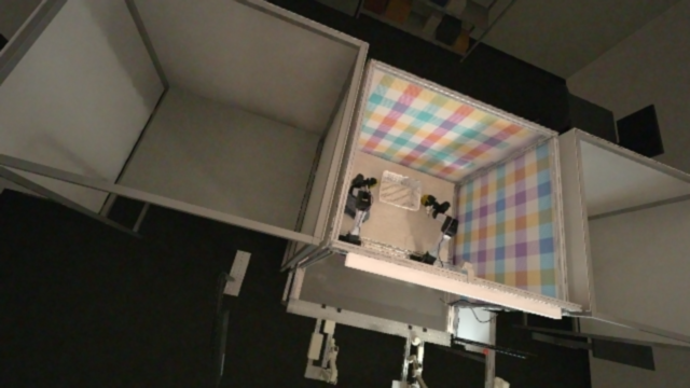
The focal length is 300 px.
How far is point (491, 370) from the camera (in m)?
2.225
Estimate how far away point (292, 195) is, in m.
2.206
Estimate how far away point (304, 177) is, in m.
2.276
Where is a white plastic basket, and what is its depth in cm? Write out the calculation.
Position in the image: (398, 202)
Edge pixels: (379, 184), (420, 196)
Span in pixels = √((420 - 379)² + (196 - 184)²) = 43 px
True span ≈ 34.1 cm
Distance = focal length × true span / span in pixels = 300 × 34.1 / 43 = 237.9 cm
